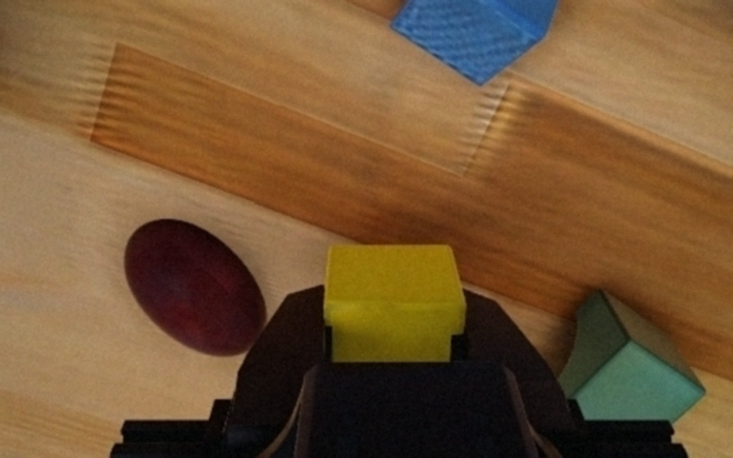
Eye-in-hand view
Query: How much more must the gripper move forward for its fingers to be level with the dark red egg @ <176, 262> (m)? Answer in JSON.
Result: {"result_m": 0.034}
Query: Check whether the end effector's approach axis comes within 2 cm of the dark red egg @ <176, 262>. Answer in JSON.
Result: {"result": false}
